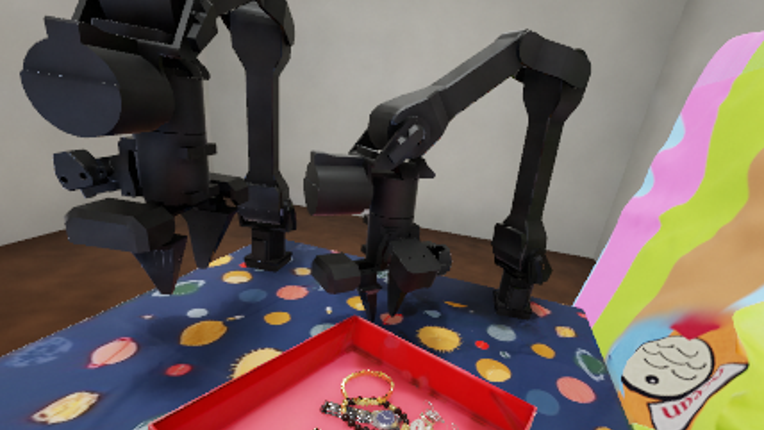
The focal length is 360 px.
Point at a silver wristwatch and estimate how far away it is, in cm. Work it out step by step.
Pixel: (390, 423)
Edge pixels: (350, 418), (401, 421)
Size in the image = √((401 - 350)² + (421 - 418)²) = 51 px
Physical size ≈ 5.2 cm
Distance from the camera = focal length × physical size / size in the image = 360 × 5.2 / 51 = 36.7 cm
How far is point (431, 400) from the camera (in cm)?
40.7
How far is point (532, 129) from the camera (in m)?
0.52
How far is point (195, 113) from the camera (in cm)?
31.5
